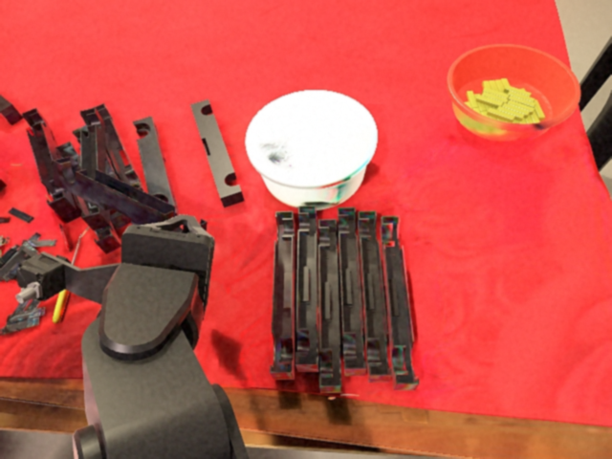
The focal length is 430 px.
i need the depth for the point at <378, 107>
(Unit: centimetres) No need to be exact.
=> 65 cm
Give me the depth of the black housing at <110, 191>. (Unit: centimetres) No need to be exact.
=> 44 cm
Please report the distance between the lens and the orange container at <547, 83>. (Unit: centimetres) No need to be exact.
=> 62 cm
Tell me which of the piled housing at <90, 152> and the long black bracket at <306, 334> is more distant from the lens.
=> The piled housing
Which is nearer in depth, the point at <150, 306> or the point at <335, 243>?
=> The point at <150, 306>
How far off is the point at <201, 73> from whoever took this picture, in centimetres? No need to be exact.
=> 72 cm
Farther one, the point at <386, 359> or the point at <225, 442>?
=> The point at <386, 359>
